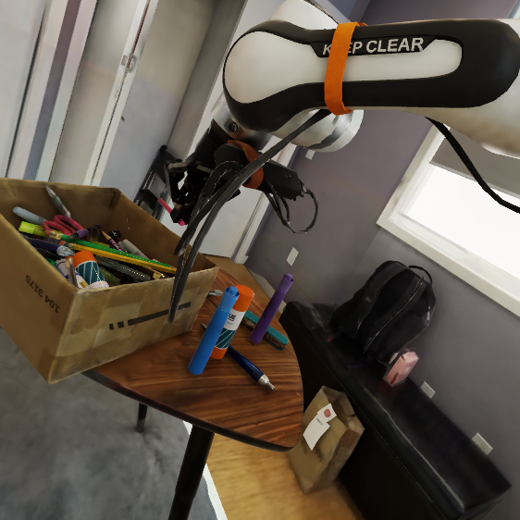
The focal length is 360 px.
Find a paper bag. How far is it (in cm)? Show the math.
Location: (335, 429)
Edge pixels: (297, 481), (348, 399)
Apparent size = √((348 − 297)² + (481 − 399)²) = 97 px
Real size ≈ 40.5 cm
Distance from the camera = focal length × real size / apparent size = 360 × 40.5 / 97 = 150.3 cm
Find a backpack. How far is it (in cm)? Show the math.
Location: (377, 321)
Edge pixels: (364, 283), (417, 335)
Apparent size = √((417 − 364)² + (335 − 283)²) = 74 px
Real size ≈ 37.7 cm
Distance from the camera = focal length × real size / apparent size = 360 × 37.7 / 74 = 183.4 cm
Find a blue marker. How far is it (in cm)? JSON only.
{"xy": [217, 327], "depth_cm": 41.4}
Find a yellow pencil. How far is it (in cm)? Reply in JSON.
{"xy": [115, 255], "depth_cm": 47.3}
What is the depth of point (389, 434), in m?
1.450
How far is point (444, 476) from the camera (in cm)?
130.9
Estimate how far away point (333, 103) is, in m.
0.297
